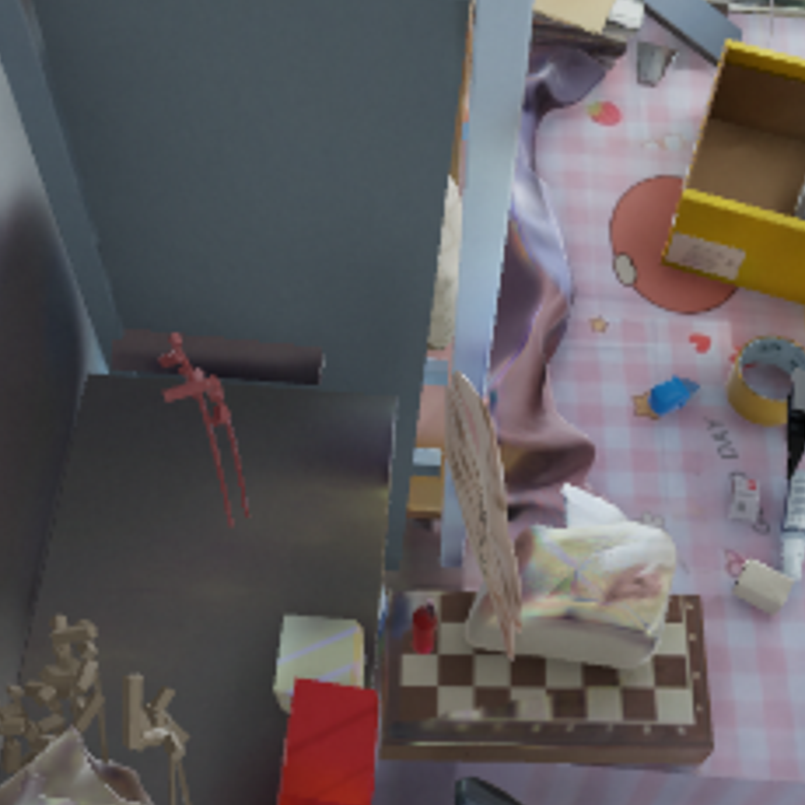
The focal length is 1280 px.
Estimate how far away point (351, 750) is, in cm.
76.6
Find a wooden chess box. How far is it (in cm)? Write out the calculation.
Position in the image: (456, 698)
Edges: (381, 676), (706, 680)
Size in the image = √((706 − 381)² + (680 − 676)²) = 325 px
Actual size ≈ 28.9 cm
Depth = focal length × actual size / size in the image = 1280 × 28.9 / 325 = 113.8 cm
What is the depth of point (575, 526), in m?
1.140
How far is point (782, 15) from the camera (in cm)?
162.1
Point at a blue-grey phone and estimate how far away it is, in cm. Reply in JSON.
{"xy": [701, 26], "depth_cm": 155.6}
